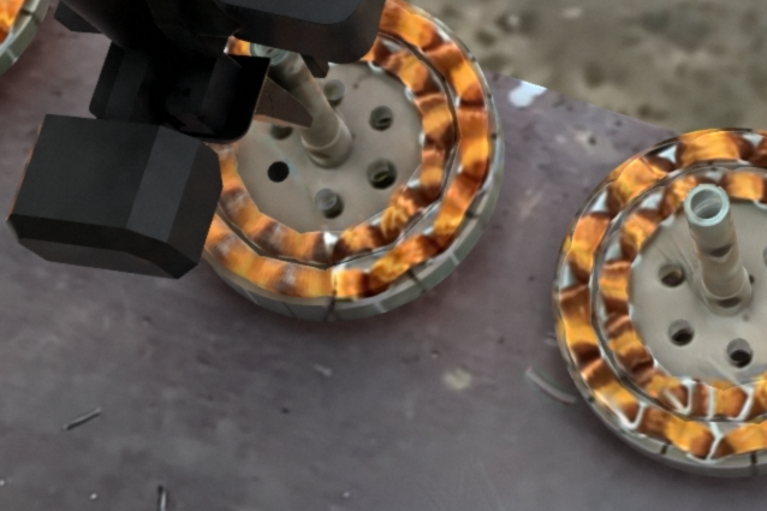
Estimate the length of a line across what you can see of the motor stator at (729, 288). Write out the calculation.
Real size: about 12.6 cm
Edge pixels: (729, 127), (729, 477)
Size in pixels = 477 - 127 = 350 px
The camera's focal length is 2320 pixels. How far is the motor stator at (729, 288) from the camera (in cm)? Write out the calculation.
Distance = focal length * real size / size in pixels = 2320 * 12.6 / 350 = 83.5 cm
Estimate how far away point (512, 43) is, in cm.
211.6
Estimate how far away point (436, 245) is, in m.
0.826
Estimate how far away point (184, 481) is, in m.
0.813
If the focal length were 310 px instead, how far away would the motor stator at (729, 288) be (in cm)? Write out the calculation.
Distance = focal length * real size / size in pixels = 310 * 12.6 / 350 = 11.2 cm
